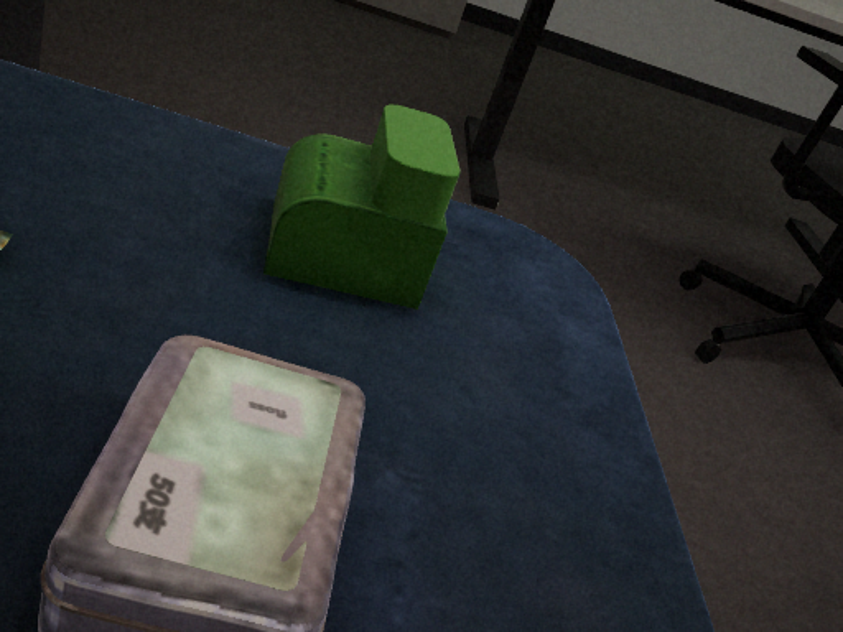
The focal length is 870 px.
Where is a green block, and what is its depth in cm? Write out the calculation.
Pixel: (382, 223)
Edge pixels: (343, 292), (386, 105)
Apparent span = √((386 - 343)² + (292 - 105)²) = 192 px
True span ≈ 8.0 cm
Distance from the camera = focal length × true span / apparent span = 870 × 8.0 / 192 = 36.2 cm
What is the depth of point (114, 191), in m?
0.36
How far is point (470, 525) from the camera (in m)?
0.26
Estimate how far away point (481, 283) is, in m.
0.39
